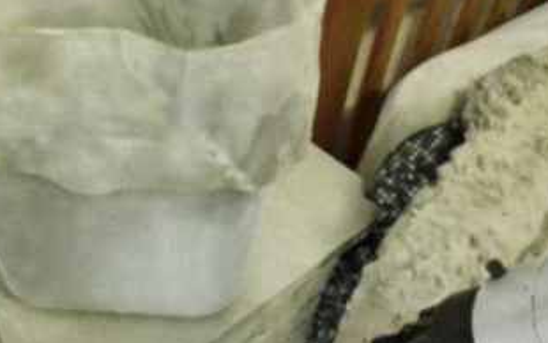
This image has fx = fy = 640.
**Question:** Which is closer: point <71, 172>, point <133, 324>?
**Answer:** Point <71, 172>

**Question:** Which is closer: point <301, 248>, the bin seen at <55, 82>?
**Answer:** The bin seen at <55, 82>

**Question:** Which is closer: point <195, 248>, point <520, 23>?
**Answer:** Point <195, 248>

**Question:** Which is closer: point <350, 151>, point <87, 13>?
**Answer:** Point <87, 13>

